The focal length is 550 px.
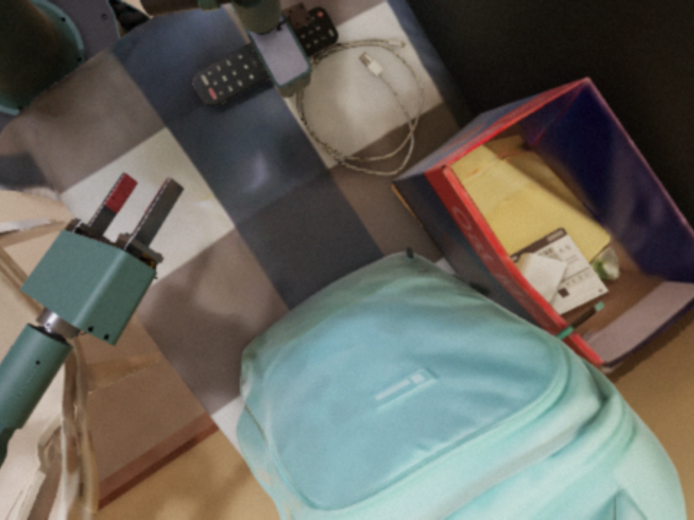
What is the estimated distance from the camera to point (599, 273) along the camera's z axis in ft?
2.465

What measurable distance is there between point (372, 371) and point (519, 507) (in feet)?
0.545

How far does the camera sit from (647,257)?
71.4 centimetres

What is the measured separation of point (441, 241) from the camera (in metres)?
0.762

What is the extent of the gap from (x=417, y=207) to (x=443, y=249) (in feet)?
0.247

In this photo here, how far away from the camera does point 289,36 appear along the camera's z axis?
0.591 meters

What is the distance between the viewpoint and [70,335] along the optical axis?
48.1cm

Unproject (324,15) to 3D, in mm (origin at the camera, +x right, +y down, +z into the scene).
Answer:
(-31, -335, 747)

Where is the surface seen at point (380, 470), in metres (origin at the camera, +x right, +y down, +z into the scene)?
(0.024, 0.149, 0.390)

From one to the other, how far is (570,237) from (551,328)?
154 mm

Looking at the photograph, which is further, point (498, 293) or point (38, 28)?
point (38, 28)

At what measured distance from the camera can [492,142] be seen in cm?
71.5

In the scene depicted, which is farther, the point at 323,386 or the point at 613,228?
the point at 613,228

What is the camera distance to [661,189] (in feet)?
1.995

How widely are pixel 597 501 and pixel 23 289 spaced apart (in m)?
0.522

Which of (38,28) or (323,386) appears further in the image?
(38,28)

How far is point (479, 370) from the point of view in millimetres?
448
